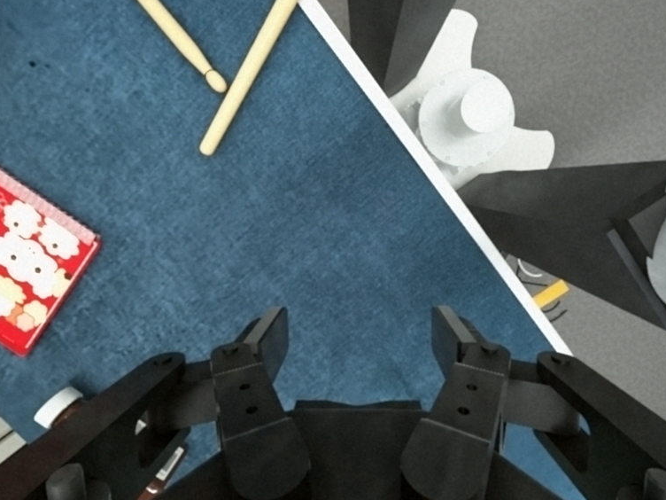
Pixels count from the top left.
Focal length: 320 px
**distance from camera to the spot at (314, 66)? [centimetres]**
approx. 31.9 cm

**What's the distance to the wooden stick near (241, 89) from the camera position? [centimetres]**
approx. 31.7 cm

**which of the spot at (111, 187) and the spot at (269, 343) does the camera see from farther away**
the spot at (111, 187)

**What is the direct line distance between the spot at (414, 158) and the wooden stick near (241, 89)? [centimetres]**
approx. 19.0 cm

**Compared with the spot at (468, 345), is the spot at (641, 296) closer to the camera?**
no

**Measure the straight-line distance from the spot at (468, 345) to the spot at (314, 66). [centimetres]**
approx. 31.3 cm

**Estimate the distance that separates the spot at (269, 343) and the spot at (111, 187). [centimetres]**
approx. 34.6 cm

